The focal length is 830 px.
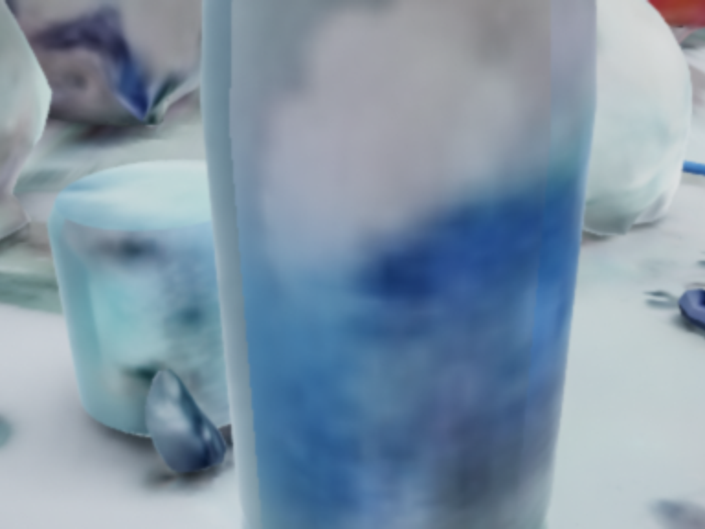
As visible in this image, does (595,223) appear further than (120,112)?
No

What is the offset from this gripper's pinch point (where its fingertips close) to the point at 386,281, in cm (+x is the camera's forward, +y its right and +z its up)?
(4.2, 0.1, 1.9)

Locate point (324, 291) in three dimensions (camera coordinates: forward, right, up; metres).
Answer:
(0.128, -0.004, -0.004)

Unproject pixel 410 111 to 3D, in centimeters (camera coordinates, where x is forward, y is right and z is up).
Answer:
(11.4, 0.8, 2.1)

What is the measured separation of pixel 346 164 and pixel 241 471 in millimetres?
76

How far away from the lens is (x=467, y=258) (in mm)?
124

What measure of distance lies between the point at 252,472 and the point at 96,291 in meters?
0.109

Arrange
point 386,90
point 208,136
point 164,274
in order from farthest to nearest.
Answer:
point 164,274 > point 208,136 > point 386,90

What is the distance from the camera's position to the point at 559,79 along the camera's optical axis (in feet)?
0.398

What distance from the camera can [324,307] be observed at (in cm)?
13.0

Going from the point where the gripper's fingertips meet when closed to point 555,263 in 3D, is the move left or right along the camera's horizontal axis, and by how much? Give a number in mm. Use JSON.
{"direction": "right", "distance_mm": 29}

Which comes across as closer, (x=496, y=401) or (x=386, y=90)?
(x=386, y=90)

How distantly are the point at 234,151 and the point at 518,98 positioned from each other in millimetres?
44

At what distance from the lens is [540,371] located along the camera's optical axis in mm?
143

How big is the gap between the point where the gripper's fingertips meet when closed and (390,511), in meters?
0.065

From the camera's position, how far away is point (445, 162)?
4.61 inches

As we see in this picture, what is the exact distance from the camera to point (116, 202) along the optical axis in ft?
0.839

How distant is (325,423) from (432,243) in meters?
0.038

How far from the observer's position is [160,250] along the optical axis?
23.9 centimetres

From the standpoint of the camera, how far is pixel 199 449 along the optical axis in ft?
0.803

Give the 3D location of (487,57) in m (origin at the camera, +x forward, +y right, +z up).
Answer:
(0.114, 0.019, 0.029)

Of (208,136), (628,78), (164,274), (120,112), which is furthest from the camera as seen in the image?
(120,112)

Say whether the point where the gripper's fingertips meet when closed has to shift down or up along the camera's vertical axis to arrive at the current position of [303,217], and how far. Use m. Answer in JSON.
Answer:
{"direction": "up", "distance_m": 0.029}

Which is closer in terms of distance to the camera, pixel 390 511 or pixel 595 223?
pixel 390 511

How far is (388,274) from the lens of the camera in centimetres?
12.4

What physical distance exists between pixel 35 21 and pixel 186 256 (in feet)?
1.034

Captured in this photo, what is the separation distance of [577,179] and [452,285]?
0.028m
